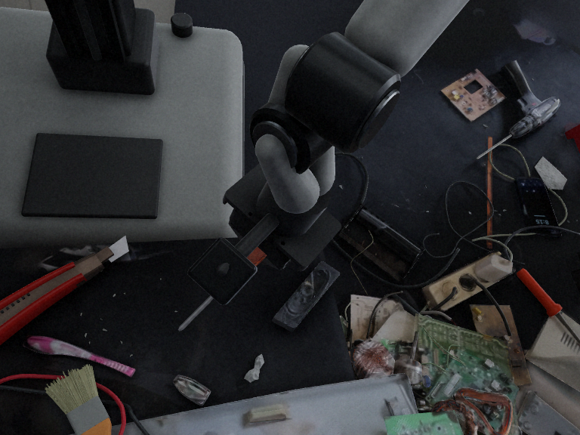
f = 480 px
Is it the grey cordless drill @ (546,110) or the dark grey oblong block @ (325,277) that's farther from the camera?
the grey cordless drill

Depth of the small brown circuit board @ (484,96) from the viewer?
1.25 metres

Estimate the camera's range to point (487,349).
0.88 metres

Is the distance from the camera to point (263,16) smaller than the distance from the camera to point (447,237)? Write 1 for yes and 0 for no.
0

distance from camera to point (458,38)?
1.34 metres

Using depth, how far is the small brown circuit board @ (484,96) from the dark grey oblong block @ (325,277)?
0.93 metres

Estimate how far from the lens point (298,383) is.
0.54 metres

